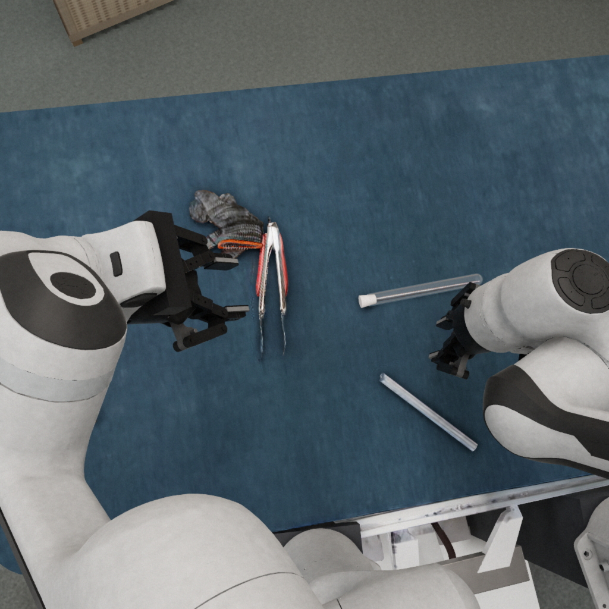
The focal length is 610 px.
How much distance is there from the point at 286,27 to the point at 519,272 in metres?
1.59

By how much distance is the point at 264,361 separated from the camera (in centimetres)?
98.0

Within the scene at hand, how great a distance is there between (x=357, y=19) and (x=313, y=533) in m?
1.67

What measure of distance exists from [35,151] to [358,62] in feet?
4.04

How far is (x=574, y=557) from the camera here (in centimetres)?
101.0

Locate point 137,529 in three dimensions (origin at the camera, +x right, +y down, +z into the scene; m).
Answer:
(-0.079, 0.106, 0.288)

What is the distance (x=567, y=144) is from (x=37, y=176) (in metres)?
0.93

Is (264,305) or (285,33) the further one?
(285,33)

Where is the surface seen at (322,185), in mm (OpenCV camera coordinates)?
(31, -206, 1052)

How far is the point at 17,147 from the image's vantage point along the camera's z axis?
101.9 centimetres

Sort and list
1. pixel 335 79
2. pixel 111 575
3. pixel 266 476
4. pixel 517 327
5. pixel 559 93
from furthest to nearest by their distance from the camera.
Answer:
pixel 335 79, pixel 559 93, pixel 266 476, pixel 517 327, pixel 111 575

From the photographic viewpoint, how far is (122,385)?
95.3cm

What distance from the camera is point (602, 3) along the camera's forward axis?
6.802ft

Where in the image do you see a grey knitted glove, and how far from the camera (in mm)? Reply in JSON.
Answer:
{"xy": [230, 221], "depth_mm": 1000}

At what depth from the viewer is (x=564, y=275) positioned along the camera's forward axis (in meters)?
0.59

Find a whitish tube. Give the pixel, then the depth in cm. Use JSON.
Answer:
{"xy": [434, 416], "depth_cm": 97.0}

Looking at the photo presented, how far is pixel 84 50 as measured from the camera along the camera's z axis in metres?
1.88

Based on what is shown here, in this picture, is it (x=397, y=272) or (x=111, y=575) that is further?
(x=397, y=272)

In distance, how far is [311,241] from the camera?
102.9cm
